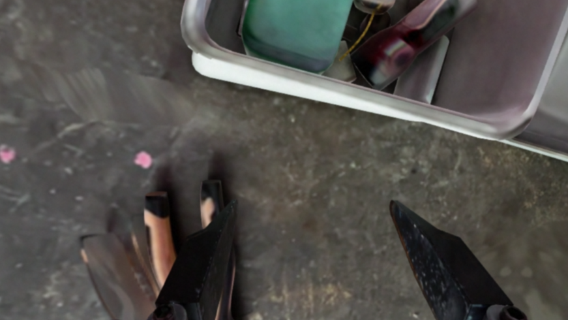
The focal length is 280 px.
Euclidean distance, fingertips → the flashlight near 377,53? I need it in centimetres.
About 11.4 centimetres straight-line.
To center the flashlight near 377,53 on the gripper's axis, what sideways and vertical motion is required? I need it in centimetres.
Go 4.9 centimetres to the right and 6.0 centimetres up.
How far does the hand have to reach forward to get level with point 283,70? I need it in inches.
Looks like 1.1 inches.
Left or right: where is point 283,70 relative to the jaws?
Pretty sure it's left.
